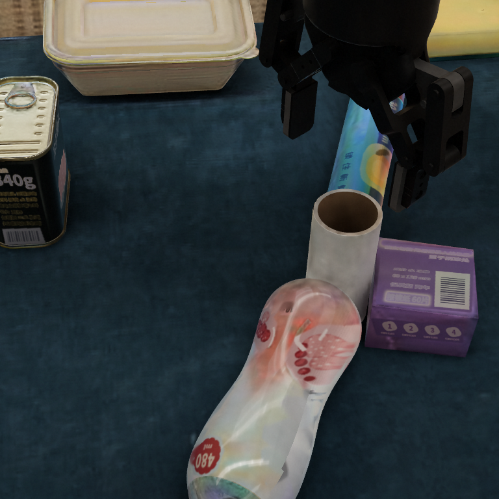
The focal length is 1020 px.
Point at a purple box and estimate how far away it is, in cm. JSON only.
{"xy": [418, 299], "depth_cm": 69.5}
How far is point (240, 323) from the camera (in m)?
0.73
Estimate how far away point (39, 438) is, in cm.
66.1
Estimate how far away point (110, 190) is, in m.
0.83
